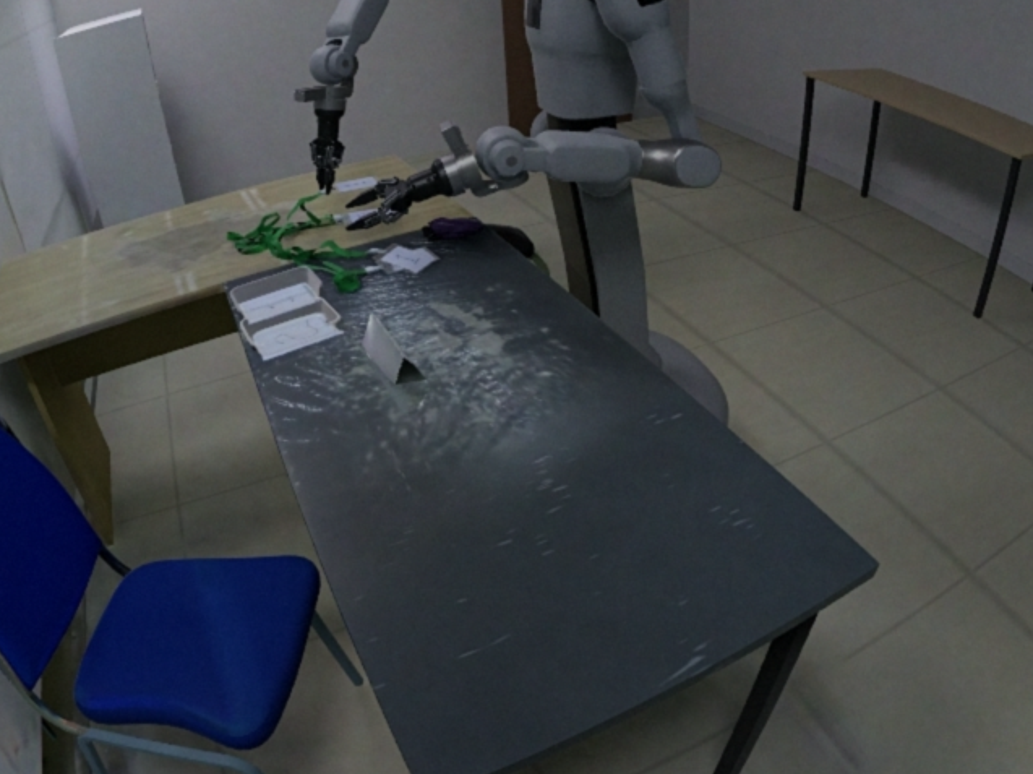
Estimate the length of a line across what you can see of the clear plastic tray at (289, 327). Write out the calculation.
Actual size ≈ 17.2 cm
Edge pixels: (248, 341), (337, 311)
Apparent size = √((337 - 248)² + (341 - 311)²) = 94 px
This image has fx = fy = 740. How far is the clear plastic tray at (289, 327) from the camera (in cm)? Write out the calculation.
Distance from the camera = focal length × actual size / apparent size = 740 × 17.2 / 94 = 135.4 cm
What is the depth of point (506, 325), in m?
1.303
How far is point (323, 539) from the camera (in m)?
0.922
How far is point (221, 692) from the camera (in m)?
1.013
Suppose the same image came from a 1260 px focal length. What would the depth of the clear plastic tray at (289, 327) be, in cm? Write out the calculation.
Distance from the camera = focal length × actual size / apparent size = 1260 × 17.2 / 94 = 230.6 cm
